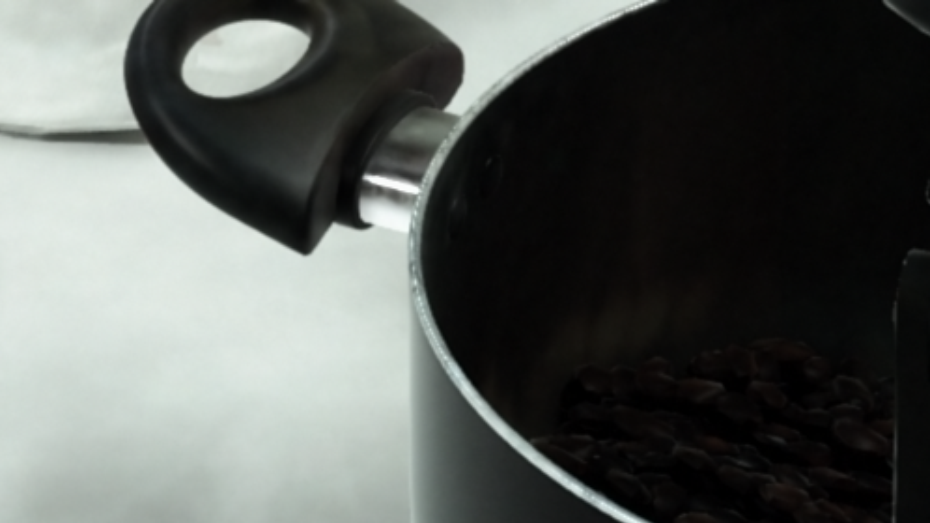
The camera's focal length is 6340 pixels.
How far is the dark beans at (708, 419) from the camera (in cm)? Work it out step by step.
True size ≈ 4.6 cm
Edges: (571, 380), (784, 441)
Apparent size = sqrt((784 - 571)^2 + (441 - 380)^2) = 222 px
Depth = focal length * true size / apparent size = 6340 * 4.6 / 222 = 131.4 cm
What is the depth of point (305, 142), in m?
1.25
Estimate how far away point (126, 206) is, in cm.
142.7
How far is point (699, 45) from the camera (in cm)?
130.6
